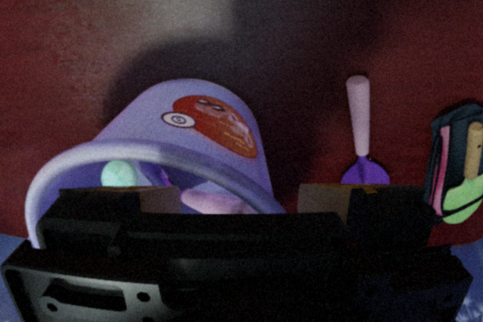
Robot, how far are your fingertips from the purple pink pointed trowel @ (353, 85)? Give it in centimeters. 20.4
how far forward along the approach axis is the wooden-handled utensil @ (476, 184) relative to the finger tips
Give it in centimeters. 17.3
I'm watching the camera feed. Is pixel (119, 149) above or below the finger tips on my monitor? Above.
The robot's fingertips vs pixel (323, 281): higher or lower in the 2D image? Higher.
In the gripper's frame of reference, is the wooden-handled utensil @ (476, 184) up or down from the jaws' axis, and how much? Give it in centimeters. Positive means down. 7.7
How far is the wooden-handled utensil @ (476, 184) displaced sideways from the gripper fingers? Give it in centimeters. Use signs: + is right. 31.3
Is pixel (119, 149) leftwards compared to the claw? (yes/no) Yes.
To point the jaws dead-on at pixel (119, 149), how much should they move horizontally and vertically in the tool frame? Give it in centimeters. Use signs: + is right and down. -6.5, -1.7
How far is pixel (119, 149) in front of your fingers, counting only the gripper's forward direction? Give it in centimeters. 2.7
